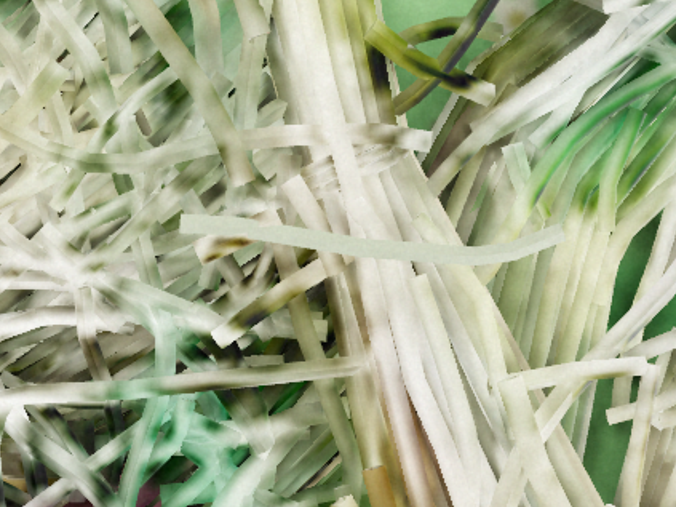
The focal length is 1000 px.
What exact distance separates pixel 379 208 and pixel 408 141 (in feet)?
0.040

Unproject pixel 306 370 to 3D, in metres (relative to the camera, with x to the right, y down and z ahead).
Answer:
(-0.006, 0.020, 0.173)

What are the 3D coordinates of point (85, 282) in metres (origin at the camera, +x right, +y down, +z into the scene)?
(-0.044, 0.005, 0.172)

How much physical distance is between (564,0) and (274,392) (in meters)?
0.094

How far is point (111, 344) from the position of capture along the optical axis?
18.7 cm

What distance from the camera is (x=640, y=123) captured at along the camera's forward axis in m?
0.195

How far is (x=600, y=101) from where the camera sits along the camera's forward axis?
190 mm

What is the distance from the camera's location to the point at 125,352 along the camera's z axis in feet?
0.622

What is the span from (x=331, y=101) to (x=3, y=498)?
0.088 meters

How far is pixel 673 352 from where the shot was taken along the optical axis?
0.203m

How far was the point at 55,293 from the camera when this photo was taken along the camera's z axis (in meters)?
0.184

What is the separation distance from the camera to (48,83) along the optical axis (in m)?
0.168

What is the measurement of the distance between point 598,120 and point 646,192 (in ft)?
0.070

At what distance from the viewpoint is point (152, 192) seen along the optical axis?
0.565 ft

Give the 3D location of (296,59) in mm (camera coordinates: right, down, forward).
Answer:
(-7, -33, 168)

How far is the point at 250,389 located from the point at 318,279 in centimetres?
2.6

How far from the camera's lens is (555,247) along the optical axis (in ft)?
0.648
